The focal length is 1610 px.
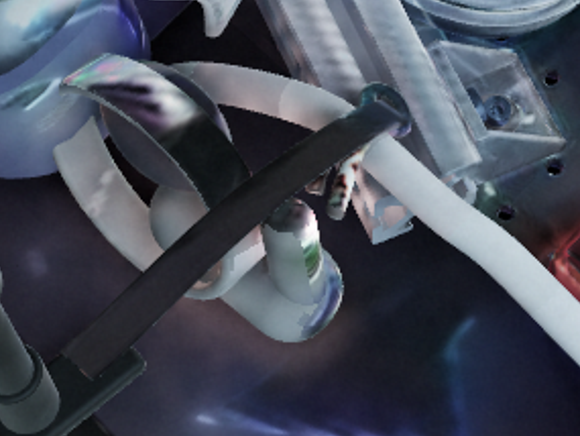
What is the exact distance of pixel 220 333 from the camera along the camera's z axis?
0.564 metres

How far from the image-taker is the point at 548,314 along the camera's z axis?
1.676 ft

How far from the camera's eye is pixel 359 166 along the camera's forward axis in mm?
510

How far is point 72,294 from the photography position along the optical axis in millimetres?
572

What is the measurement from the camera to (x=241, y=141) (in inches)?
23.33

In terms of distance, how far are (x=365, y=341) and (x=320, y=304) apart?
3.2 centimetres

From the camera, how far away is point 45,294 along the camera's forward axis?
0.572 metres

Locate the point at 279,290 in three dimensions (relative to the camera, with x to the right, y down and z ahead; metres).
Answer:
(-0.003, 0.024, 0.532)

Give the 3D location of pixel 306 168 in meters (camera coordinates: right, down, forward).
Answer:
(0.005, -0.015, 0.486)

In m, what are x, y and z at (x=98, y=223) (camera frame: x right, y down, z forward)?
(-0.068, 0.002, 0.572)

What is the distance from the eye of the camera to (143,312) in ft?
1.466

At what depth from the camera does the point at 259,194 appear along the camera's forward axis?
0.474 m

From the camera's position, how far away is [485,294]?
56.6cm
